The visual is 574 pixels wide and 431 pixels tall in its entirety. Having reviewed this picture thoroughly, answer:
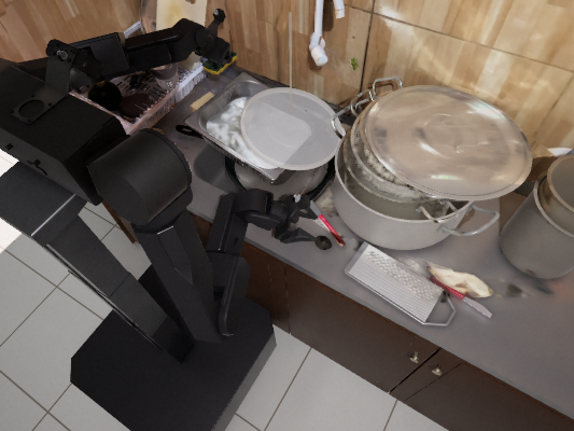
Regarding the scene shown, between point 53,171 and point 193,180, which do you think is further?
point 193,180

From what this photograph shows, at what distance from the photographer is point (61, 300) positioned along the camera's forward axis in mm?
1904

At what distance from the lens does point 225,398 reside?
4.669 ft

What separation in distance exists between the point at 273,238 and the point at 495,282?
1.924ft

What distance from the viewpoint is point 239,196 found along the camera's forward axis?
960 mm

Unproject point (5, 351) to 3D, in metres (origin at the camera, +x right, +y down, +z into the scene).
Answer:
(-1.255, 0.608, 1.781)

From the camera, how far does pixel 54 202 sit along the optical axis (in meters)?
0.689

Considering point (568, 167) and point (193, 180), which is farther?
point (193, 180)

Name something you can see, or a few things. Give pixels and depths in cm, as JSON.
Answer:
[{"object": "large metal pot lid", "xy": [495, 155], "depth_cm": 92.0}, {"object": "metal grater", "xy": [389, 272], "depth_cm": 104.1}]

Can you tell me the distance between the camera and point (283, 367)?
67.43 inches

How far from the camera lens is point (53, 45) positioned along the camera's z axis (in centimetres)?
66.2

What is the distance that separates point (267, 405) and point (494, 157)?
1.282 metres

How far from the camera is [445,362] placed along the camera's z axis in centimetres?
107.8

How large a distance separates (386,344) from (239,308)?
0.546 m

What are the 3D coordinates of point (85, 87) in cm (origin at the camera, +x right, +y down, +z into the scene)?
(-69.9, -44.3, 138.8)

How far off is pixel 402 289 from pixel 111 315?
3.835ft

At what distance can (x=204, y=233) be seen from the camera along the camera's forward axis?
134.1 centimetres

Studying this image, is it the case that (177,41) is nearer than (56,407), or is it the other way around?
(177,41)
